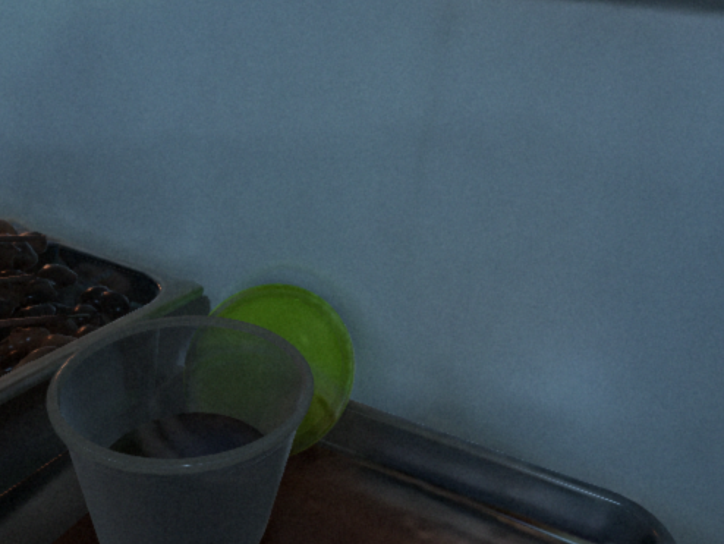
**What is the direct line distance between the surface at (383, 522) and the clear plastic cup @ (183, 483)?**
approximately 156 mm

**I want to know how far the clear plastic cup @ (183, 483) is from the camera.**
approximately 227 mm

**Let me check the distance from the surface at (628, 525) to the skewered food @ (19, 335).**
approximately 401 mm

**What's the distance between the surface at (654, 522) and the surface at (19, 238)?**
approximately 441 mm

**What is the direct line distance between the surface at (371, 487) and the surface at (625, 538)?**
approximately 166 mm

